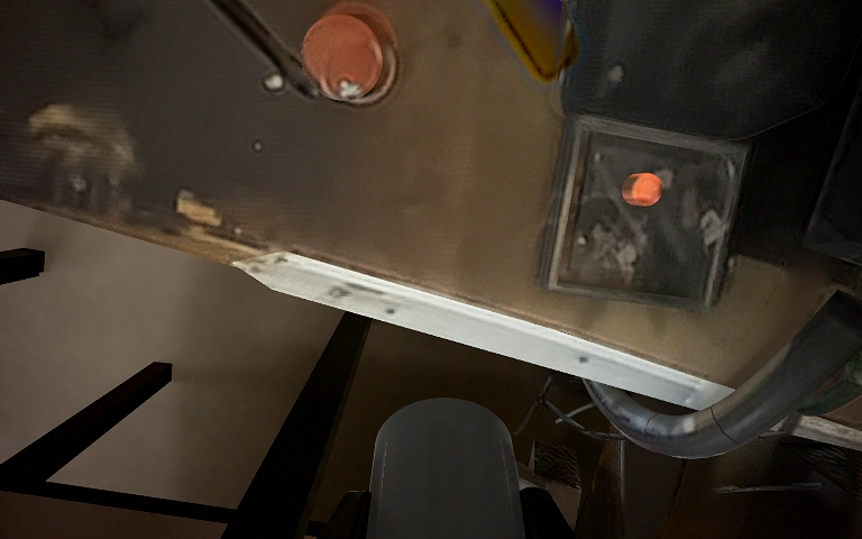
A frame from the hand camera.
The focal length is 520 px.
To get the tool pointing straight at the red round cap @ 339,43, which way do I go and by how much?

Left: 0.041 meters and up: 0.070 meters

What's the distance between the gripper's fingertips and the black square tray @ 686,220?

About 0.172 meters

how far r the fingers from the small orange cap @ 636,189

About 0.153 meters

Where does the hose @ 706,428 sit, left or right, with respect to the gripper?

Right

Is the hose beyond where the jaws end up after a 0.24 meters advance along their pointing direction? (yes/no)

No

